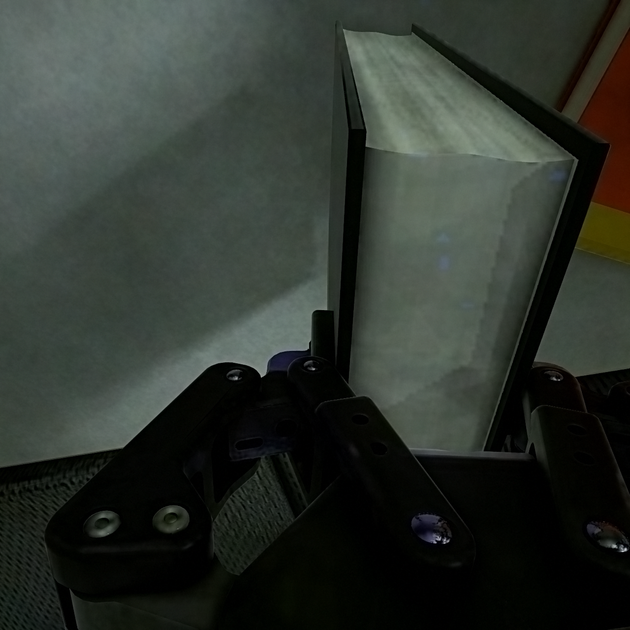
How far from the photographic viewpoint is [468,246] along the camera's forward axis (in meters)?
0.107

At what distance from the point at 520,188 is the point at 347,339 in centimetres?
4.9

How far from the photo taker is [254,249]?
428 millimetres

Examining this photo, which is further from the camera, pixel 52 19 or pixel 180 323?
pixel 180 323

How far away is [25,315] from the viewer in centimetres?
47.2

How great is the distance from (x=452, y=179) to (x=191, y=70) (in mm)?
318

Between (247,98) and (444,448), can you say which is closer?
(444,448)

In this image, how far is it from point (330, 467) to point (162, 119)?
0.346 meters

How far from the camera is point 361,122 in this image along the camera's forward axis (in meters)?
0.093

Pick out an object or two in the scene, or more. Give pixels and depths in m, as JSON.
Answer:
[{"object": "book", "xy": [416, 254], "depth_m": 0.108}]

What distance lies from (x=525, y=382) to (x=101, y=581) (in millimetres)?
100

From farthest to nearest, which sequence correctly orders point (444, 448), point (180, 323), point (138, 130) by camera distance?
1. point (180, 323)
2. point (138, 130)
3. point (444, 448)

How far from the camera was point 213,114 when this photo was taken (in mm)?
370

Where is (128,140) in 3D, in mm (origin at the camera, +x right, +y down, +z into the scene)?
(-144, -135, 382)

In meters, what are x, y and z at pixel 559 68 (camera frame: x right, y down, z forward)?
(0.171, -0.173, 0.347)

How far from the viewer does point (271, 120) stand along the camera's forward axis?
1.217ft

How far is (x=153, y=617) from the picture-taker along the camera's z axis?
7.1cm

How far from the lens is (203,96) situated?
1.193 feet
